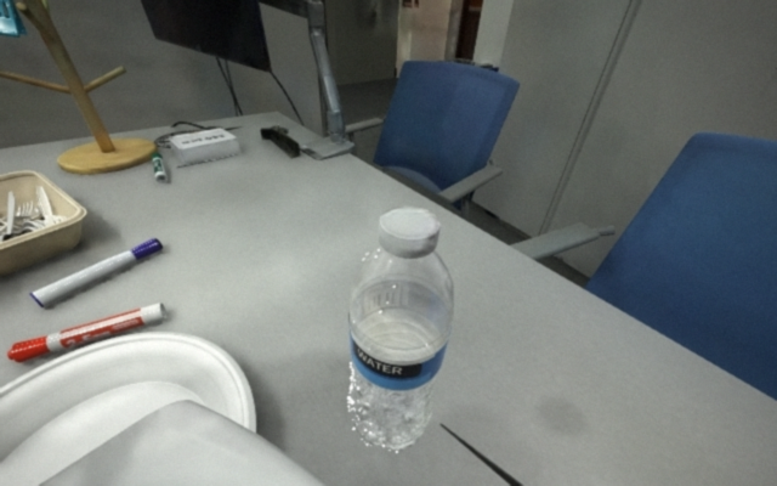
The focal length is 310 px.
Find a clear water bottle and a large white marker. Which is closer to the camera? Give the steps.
Clear water bottle: at (396, 382), depth ≈ 17.9 cm
Large white marker: at (118, 264), depth ≈ 38.5 cm
Compare the depths: 17.9 < 38.5
Closer: clear water bottle
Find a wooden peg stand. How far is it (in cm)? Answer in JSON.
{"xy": [83, 163], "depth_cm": 59.9}
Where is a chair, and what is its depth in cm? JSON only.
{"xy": [448, 99], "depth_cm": 101.0}
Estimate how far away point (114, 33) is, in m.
1.07
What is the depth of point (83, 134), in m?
1.14
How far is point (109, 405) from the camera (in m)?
0.26
